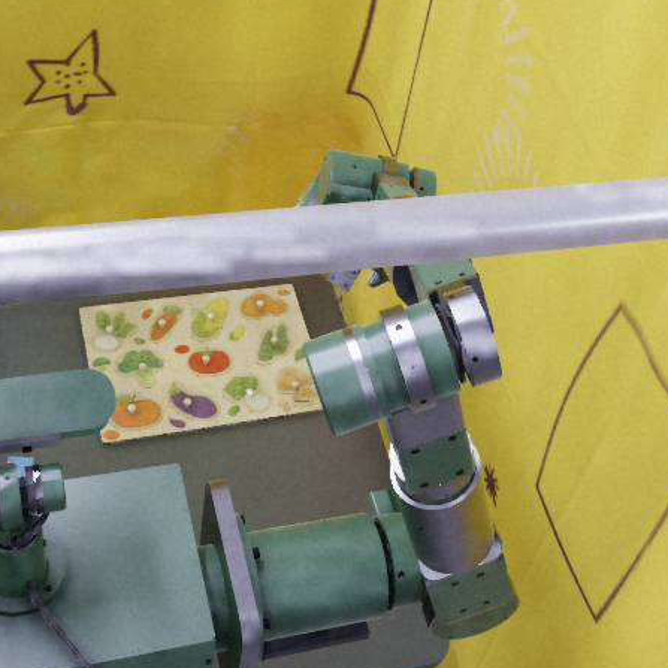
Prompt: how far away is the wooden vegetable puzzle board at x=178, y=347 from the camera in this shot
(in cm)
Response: 167.3

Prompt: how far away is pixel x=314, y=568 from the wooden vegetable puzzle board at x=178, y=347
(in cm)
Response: 67.3

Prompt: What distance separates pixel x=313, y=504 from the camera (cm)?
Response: 155.0

